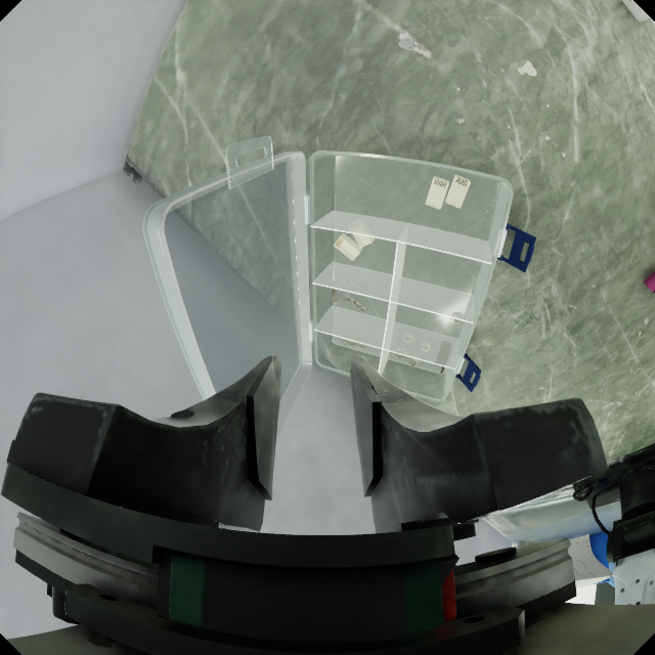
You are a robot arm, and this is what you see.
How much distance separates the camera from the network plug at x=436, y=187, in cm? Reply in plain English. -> Looking through the camera, the network plug at x=436, y=187 is about 18.8 cm away.
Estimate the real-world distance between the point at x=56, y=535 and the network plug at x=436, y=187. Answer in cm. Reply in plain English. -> The point at x=56, y=535 and the network plug at x=436, y=187 are 23.5 cm apart.
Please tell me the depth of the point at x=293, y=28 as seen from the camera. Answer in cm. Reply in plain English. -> The camera sees the point at x=293, y=28 at a depth of 15.4 cm.
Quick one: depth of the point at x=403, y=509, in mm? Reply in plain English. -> The camera sees the point at x=403, y=509 at a depth of 61 mm.
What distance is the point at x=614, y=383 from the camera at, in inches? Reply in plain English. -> The point at x=614, y=383 has a depth from the camera of 8.2 in.
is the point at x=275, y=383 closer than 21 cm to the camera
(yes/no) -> Yes.
